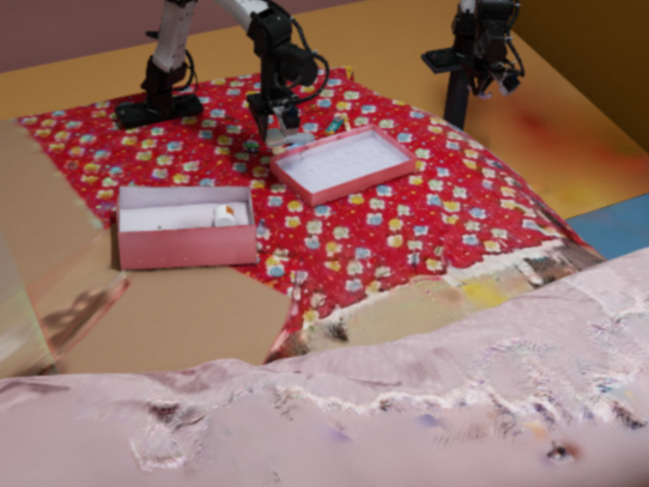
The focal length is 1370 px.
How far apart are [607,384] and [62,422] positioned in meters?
0.93

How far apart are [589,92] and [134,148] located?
1.74 m

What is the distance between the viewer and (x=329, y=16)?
14.767 feet

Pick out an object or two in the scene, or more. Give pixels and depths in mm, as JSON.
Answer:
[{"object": "pink box", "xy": [196, 218], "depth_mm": 2903}]

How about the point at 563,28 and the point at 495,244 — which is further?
the point at 563,28

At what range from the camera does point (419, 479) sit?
2204 mm

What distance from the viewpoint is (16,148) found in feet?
10.26

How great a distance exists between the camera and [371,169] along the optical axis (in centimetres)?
309.8

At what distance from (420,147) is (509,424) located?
1.04 metres

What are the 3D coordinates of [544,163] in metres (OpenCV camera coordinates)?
(0.652, -0.238, 4.026)

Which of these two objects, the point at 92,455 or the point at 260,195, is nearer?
the point at 92,455

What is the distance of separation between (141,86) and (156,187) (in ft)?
1.23

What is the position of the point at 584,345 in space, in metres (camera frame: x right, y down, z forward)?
(0.473, 0.185, 2.466)

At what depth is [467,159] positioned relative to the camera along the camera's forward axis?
316.8cm

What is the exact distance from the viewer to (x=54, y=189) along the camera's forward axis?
3006 millimetres

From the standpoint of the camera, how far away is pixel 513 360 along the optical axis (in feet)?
7.92

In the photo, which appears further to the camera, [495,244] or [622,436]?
[495,244]

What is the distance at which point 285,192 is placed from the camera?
3.02 meters
